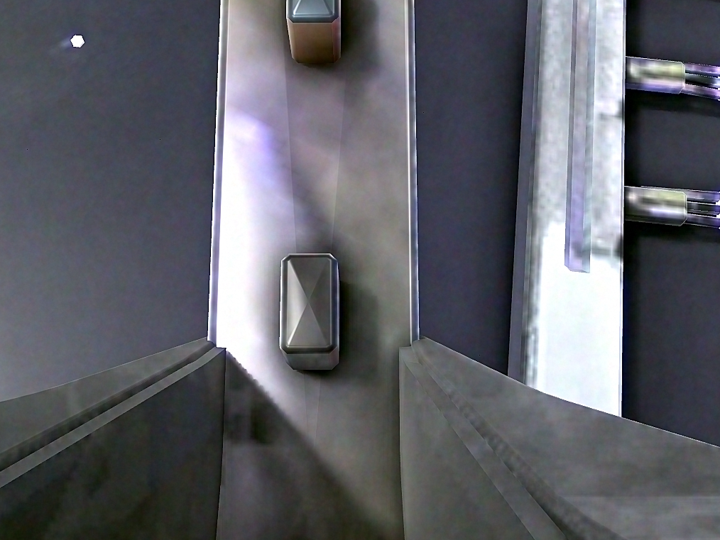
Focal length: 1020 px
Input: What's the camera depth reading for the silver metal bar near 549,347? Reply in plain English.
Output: 167 millimeters, roughly.
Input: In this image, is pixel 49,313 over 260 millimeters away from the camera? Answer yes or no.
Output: No
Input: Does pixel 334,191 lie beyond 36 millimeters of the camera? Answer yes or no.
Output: Yes
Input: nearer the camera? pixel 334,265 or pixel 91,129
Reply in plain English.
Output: Pixel 334,265 is nearer the lens.
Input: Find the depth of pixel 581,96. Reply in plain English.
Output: Depth: 186 millimeters.
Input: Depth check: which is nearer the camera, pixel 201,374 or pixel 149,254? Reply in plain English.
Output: Pretty sure it's pixel 201,374.
